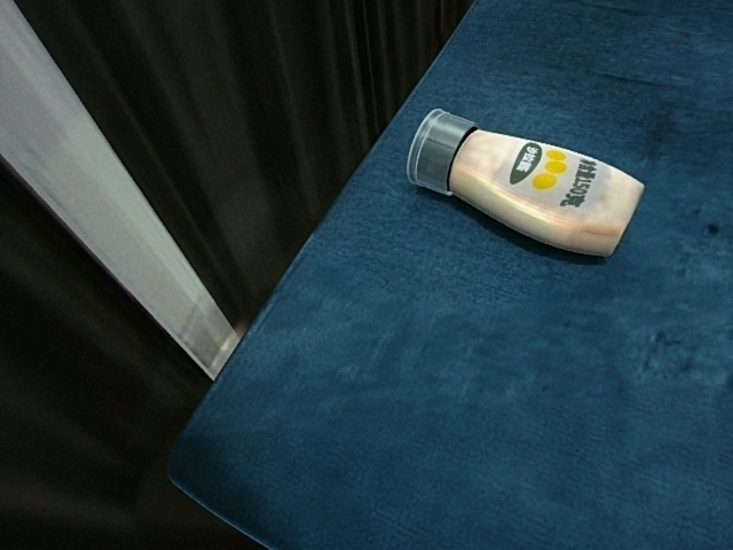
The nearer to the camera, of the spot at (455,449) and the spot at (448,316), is the spot at (455,449).
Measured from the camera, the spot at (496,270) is 12.4 in away.
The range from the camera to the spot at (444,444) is 10.3 in.
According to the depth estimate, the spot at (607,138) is 14.3 in from the camera.
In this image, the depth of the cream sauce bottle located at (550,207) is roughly 11.2 in.
